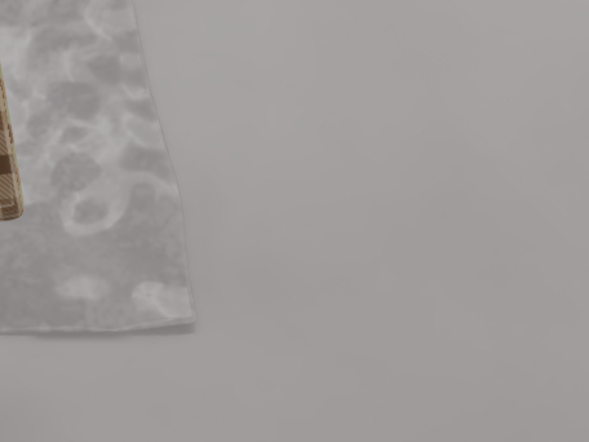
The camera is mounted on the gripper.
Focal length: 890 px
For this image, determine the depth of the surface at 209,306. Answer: 39.3 cm
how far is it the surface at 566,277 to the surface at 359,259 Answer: 11.1 cm
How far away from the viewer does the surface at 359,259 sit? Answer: 42.4 cm
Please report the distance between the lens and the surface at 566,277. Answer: 46.1 cm
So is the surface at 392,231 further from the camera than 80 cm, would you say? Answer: No
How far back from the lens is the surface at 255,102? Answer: 43.0 cm
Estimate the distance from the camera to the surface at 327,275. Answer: 41.6 cm
